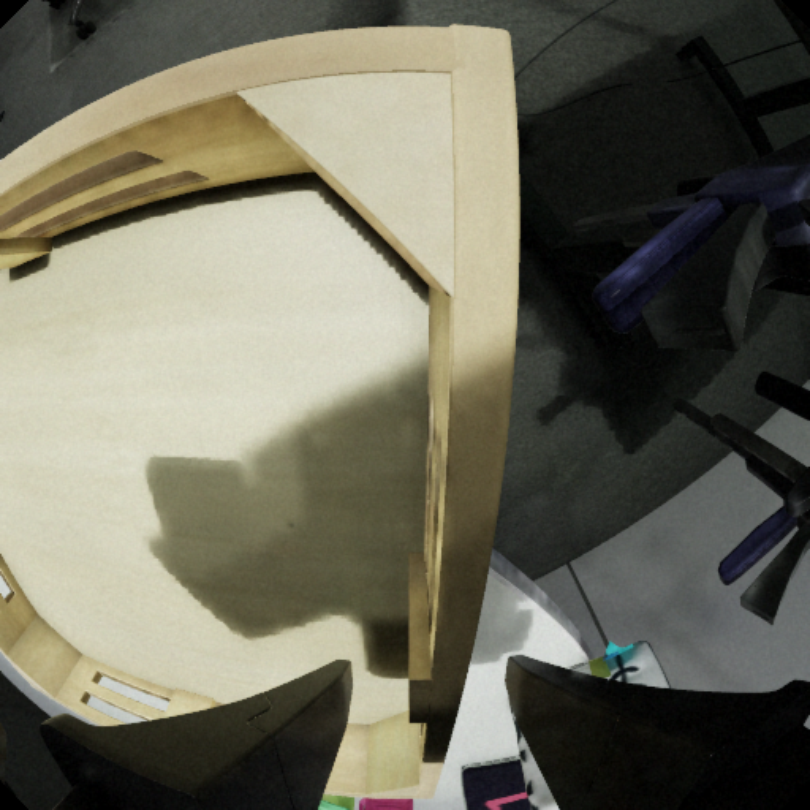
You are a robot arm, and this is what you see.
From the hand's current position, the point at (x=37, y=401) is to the left.
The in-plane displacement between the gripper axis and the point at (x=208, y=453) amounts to seven centimetres to the left and six centimetres up.
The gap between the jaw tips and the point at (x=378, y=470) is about six centimetres.
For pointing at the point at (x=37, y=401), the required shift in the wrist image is up.
